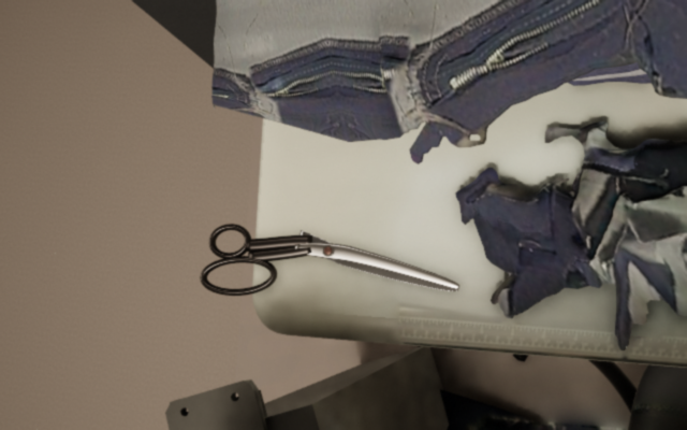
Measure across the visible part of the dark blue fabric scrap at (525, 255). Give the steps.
Actual span: about 6.7 cm
Opposite edges: (492, 263), (576, 245)
Span in the image = sqrt((576 - 492)^2 + (263 - 245)^2) = 86 px
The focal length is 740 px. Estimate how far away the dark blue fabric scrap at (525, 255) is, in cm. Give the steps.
Distance = focal length * actual span / span in the image = 740 * 6.7 / 86 = 57.7 cm
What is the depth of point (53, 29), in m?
1.658
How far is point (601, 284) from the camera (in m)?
0.586
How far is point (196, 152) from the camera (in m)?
1.549
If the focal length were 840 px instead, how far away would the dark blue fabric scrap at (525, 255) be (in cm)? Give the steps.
Distance = focal length * actual span / span in the image = 840 * 6.7 / 86 = 65.4 cm
